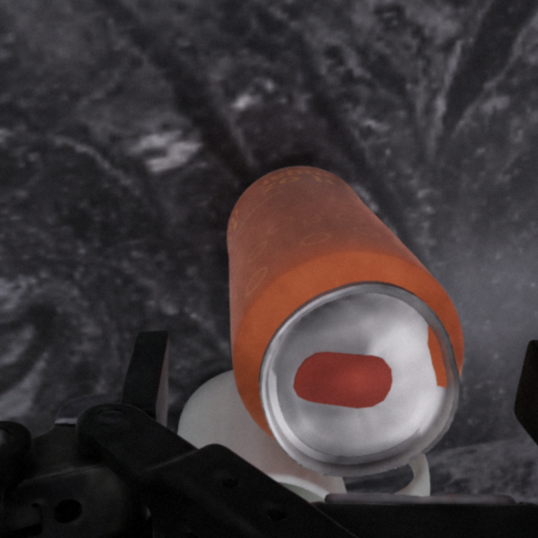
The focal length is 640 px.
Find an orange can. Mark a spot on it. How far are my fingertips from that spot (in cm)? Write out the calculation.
Where the fingertips would meet: at (337, 346), depth ≈ 17.1 cm
Orange can: at (316, 345), depth ≈ 15.9 cm
Ahead = object depth - fingertip depth = 15.9 - 17.1 = -1.2 cm
Right of the fingertips ≈ -0.7 cm
Down from the fingertips ≈ -0.1 cm
Straight-line distance = √(ahead² + right² + down²) = √((-1.2)² + (-0.7)² + (-0.1)²) = 1.4 cm
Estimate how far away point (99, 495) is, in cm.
10.9
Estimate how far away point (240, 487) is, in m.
0.086
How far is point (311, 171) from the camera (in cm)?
27.6
